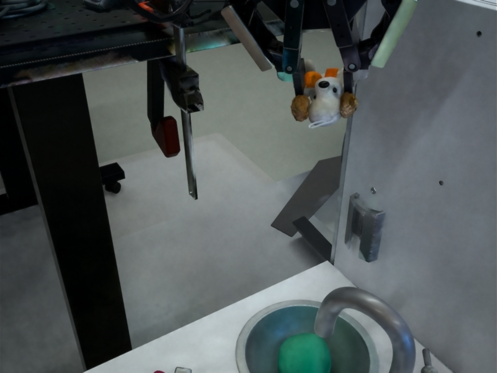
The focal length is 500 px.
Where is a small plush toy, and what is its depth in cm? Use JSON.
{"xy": [330, 86], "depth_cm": 39.4}
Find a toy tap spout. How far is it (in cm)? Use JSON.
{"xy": [339, 300], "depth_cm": 45.0}
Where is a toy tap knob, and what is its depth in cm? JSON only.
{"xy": [428, 363], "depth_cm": 49.9}
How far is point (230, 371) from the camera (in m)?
0.562
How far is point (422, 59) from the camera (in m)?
0.477
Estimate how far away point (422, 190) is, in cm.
52.5
